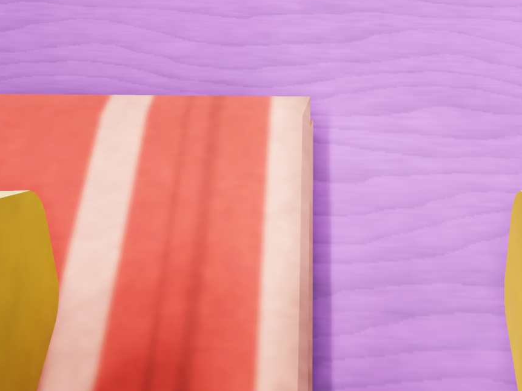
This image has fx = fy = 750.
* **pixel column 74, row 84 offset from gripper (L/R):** 4 centimeters left
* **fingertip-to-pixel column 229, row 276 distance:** 2 centimeters
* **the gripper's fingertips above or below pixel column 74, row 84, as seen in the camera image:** below
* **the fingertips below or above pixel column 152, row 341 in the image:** above
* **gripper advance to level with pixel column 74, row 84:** 6 centimeters
